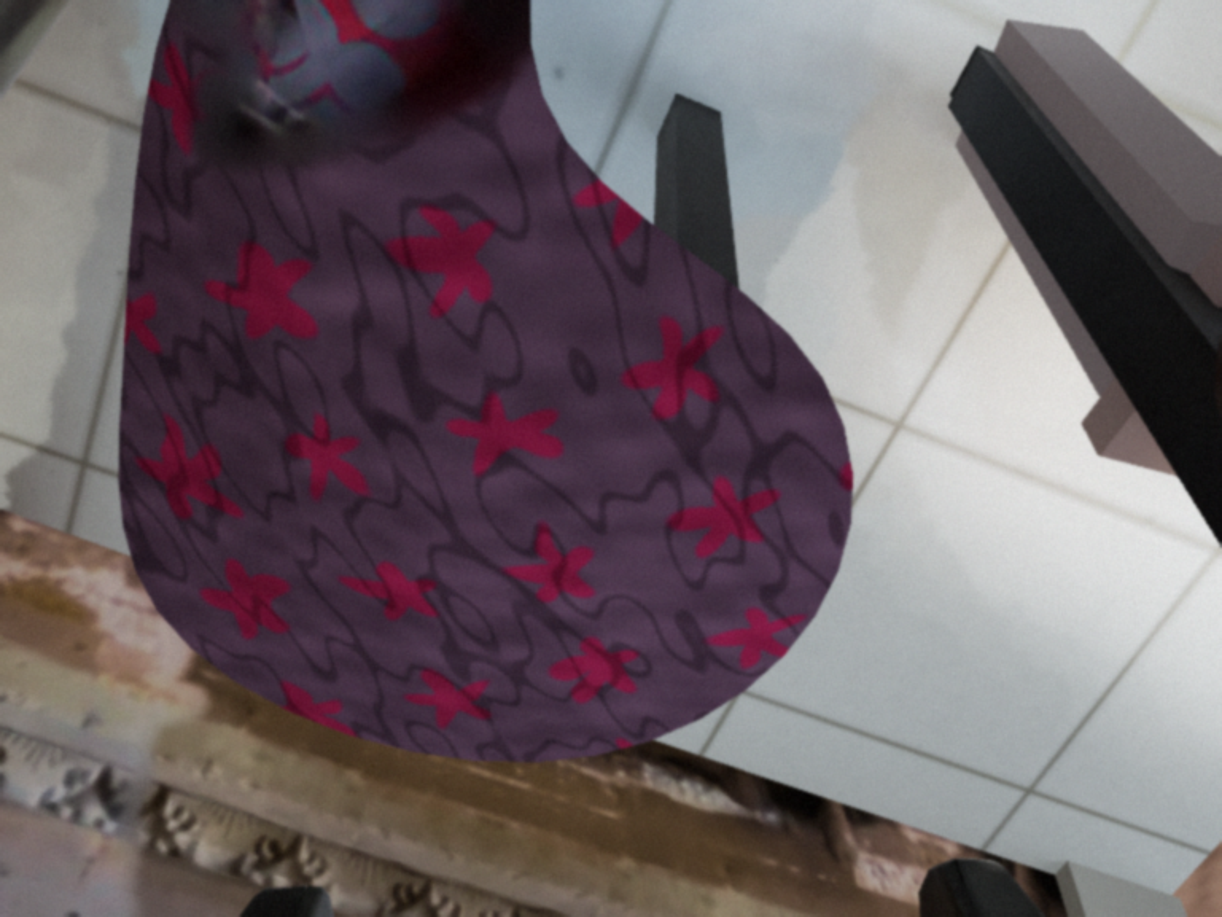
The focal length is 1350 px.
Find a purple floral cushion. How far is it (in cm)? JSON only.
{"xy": [544, 414], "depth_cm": 54.8}
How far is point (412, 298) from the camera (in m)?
0.524
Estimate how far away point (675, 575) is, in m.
0.604
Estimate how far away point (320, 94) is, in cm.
48.6
